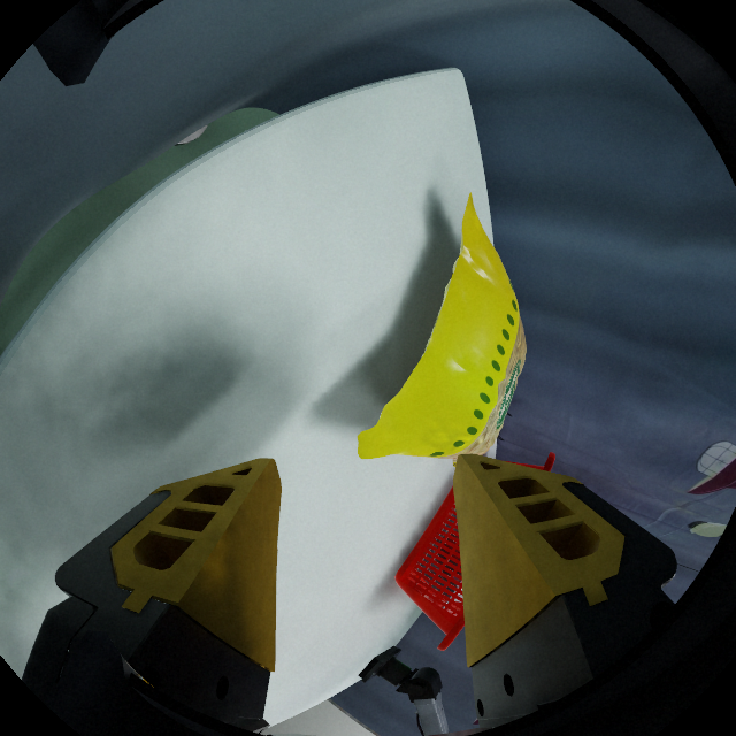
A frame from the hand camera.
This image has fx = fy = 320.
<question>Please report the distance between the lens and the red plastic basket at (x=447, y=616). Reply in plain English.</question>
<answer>The distance between the lens and the red plastic basket at (x=447, y=616) is 10.3 inches.</answer>
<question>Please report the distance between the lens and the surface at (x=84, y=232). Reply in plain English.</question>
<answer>The distance between the lens and the surface at (x=84, y=232) is 18.4 inches.</answer>
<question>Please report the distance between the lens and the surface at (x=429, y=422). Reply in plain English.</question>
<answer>The distance between the lens and the surface at (x=429, y=422) is 6.2 inches.</answer>
